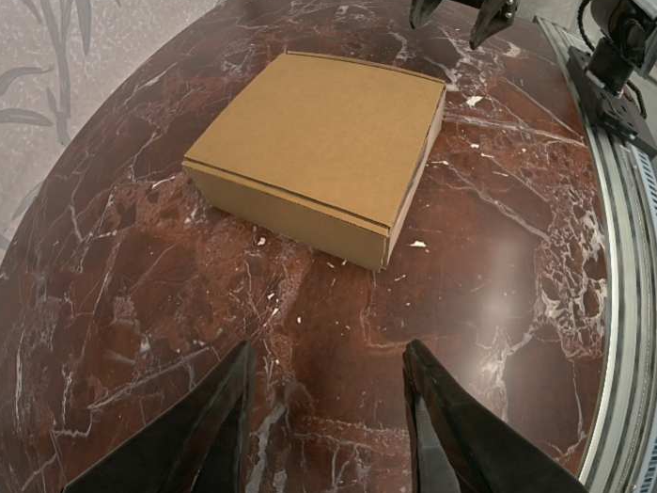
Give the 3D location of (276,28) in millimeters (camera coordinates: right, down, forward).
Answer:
(-81, -342, 366)

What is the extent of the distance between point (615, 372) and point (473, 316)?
156mm

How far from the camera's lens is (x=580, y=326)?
15.7cm

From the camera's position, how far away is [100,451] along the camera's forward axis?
14.5cm

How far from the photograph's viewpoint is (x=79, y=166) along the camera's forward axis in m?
0.286

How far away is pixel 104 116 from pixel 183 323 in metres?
0.381

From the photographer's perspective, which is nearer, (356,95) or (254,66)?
(356,95)

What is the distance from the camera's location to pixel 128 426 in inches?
6.15

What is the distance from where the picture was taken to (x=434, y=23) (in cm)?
34.4

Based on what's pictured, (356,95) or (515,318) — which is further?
(356,95)

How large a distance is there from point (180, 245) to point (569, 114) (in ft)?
1.469

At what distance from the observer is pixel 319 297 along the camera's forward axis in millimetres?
189

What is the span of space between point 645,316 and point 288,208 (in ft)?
1.064

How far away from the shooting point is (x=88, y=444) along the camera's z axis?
147 mm

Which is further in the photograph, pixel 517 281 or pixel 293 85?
pixel 293 85

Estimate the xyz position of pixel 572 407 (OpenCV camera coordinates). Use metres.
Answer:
(0.175, 0.116, 0.134)

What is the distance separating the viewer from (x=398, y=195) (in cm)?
15.6

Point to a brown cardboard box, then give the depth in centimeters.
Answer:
(328,179), 16.4 centimeters
